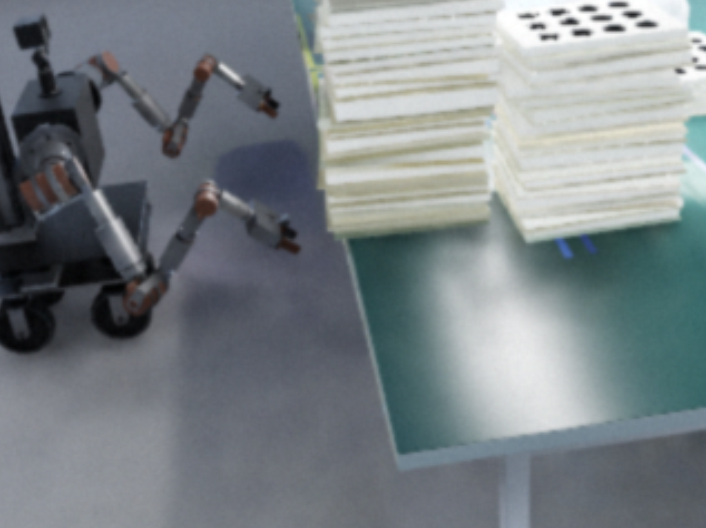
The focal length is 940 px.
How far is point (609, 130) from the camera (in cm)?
181.2
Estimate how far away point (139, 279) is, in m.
2.486
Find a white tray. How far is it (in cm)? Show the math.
Position in the image: (620, 34)
Edge pixels: (501, 38), (672, 17)
Span in the image = sqrt((672 - 501)**2 + (38 - 17)**2) = 172 px
Physical span ~ 33.2 cm
Distance = focal length * physical span / span in the image = 940 * 33.2 / 172 = 181.4 cm
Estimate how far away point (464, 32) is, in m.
1.831
